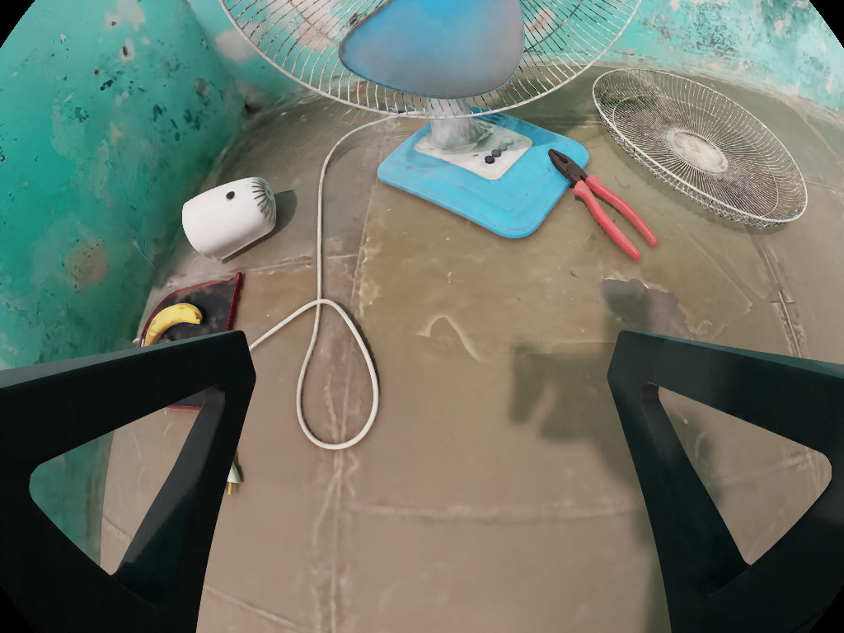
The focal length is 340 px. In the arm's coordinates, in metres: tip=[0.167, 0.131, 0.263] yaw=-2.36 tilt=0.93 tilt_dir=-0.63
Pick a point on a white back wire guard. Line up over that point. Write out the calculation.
White back wire guard: at (235, 23)
Where the gripper would land: (484, 448)
Error right in the picture: about -0.139 m
Error up in the picture: about 0.255 m
Picture right, in the arm's axes = (cos(yaw), sin(yaw)) = (cos(-2.36), sin(-2.36)) = (-0.710, -0.704)
Picture up, in the arm's axes = (-sin(yaw), cos(yaw)) = (0.704, -0.710)
Move = error right * picture right + error up * picture up = -0.139 * (-0.710, -0.704) + 0.255 * (0.704, -0.710) = (0.278, -0.083) m
New position = tip + move = (0.167, 0.131) + (0.278, -0.083) = (0.445, 0.048) m
Length of the move = sqrt(0.278^2 + (-0.083)^2) = 0.290 m
Lined up to begin with (within 0.02 m)? 0.290 >= 0.02, so no
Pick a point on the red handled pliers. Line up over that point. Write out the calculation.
Red handled pliers: at (574, 175)
Where the gripper would land: (484, 448)
Error right in the picture: about 0.151 m
Error up in the picture: about 0.315 m
Picture right, in the arm's axes = (cos(yaw), sin(yaw)) = (cos(-2.36), sin(-2.36)) = (-0.710, -0.704)
Picture up, in the arm's axes = (-sin(yaw), cos(yaw)) = (0.704, -0.710)
Move = error right * picture right + error up * picture up = 0.151 * (-0.710, -0.704) + 0.315 * (0.704, -0.710) = (0.115, -0.330) m
New position = tip + move = (0.167, 0.131) + (0.115, -0.330) = (0.282, -0.199) m
Length of the move = sqrt(0.115^2 + (-0.330)^2) = 0.349 m
Lined up to begin with (within 0.02 m)? 0.349 >= 0.02, so no
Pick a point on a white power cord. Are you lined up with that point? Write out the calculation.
White power cord: at (283, 321)
Where the gripper would land: (484, 448)
Error right in the picture: about -0.242 m
Error up in the picture: about 0.158 m
Picture right, in the arm's axes = (cos(yaw), sin(yaw)) = (cos(-2.36), sin(-2.36)) = (-0.710, -0.704)
Picture up, in the arm's axes = (-sin(yaw), cos(yaw)) = (0.704, -0.710)
Move = error right * picture right + error up * picture up = -0.242 * (-0.710, -0.704) + 0.158 * (0.704, -0.710) = (0.283, 0.058) m
New position = tip + move = (0.167, 0.131) + (0.283, 0.058) = (0.450, 0.189) m
Length of the move = sqrt(0.283^2 + 0.058^2) = 0.289 m
Lined up (within 0.02 m)? 0.289 >= 0.02, so no
